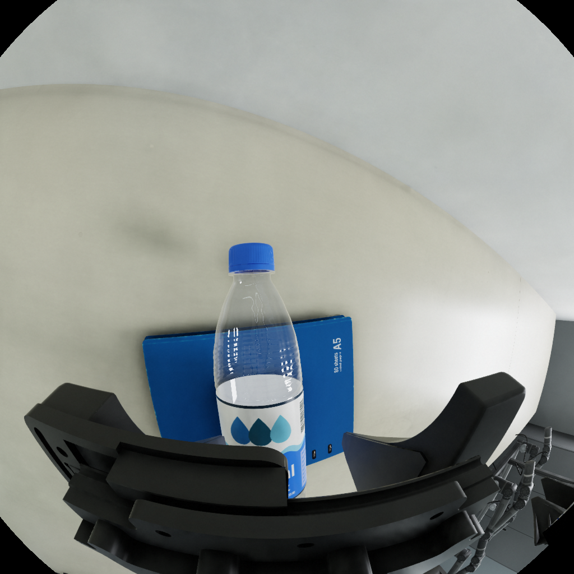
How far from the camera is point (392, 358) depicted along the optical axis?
0.936ft

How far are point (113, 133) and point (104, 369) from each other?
8.07 inches

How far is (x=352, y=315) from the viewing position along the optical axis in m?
0.258

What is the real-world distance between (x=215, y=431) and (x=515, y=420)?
48.34 inches

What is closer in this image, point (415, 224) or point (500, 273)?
point (415, 224)

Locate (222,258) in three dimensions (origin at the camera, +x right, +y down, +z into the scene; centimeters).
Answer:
(-5.3, -2.4, 20.4)

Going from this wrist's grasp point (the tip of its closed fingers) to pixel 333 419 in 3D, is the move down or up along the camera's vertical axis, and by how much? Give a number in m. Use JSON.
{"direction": "down", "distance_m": 0.038}

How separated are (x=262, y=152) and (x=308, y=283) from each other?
0.133m

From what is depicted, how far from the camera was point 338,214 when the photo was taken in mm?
249

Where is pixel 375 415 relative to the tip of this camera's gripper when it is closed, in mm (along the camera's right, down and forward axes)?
(113, 66, 141)

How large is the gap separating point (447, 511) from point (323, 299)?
0.730 feet

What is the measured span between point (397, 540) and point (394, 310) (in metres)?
0.282

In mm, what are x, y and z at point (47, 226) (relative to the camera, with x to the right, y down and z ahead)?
(-200, -51, 141)

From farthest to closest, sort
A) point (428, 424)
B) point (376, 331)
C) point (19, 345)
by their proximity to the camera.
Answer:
1. point (428, 424)
2. point (376, 331)
3. point (19, 345)

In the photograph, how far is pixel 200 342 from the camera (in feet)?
0.608

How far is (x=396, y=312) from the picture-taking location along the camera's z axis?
284mm

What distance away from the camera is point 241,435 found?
0.140 metres

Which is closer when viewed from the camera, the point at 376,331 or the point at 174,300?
the point at 174,300

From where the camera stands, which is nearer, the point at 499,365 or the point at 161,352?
the point at 161,352

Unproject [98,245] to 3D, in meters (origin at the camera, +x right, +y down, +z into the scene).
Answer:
(-0.151, -0.033, 0.162)

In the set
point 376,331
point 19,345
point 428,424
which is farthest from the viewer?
point 428,424

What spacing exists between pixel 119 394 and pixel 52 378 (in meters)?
0.068

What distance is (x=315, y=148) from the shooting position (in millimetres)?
237

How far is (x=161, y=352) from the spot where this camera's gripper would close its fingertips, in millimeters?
110

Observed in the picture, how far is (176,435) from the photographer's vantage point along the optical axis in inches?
6.73

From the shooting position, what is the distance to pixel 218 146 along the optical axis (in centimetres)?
19.9

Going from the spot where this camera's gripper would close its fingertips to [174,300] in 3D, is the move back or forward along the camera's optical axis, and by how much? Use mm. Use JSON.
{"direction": "forward", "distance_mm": 52}
